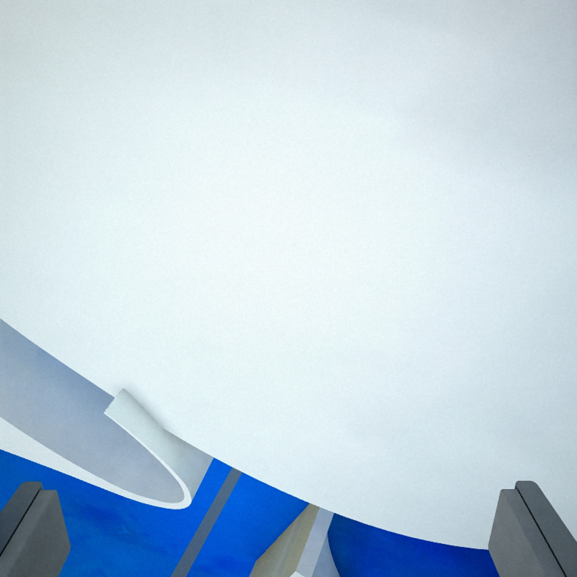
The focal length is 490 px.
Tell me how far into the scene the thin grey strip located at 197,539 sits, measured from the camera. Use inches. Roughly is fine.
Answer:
I'd estimate 15 inches.
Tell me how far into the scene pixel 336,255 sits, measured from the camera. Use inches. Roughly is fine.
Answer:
I'd estimate 10 inches.
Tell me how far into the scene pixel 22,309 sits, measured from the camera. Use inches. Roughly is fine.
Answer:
I'd estimate 16 inches.
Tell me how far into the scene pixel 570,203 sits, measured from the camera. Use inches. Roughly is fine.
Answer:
I'd estimate 8 inches.
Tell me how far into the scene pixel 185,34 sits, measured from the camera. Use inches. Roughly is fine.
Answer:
I'd estimate 9 inches.
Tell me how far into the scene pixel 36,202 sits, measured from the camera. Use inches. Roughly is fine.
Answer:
I'd estimate 13 inches.
